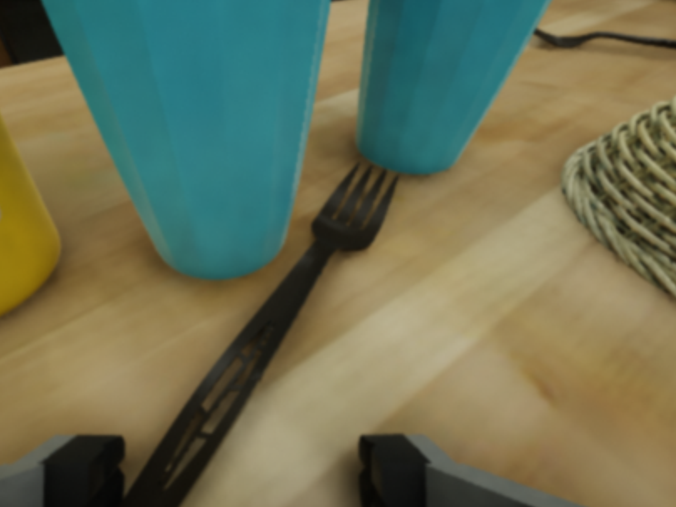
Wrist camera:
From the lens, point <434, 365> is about 0.113 meters away.
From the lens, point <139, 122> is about 0.074 meters away.
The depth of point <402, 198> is 0.171 meters.
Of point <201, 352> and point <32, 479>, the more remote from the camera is point <201, 352>.
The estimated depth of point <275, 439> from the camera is 0.089 meters.
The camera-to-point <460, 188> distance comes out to 0.182 meters.
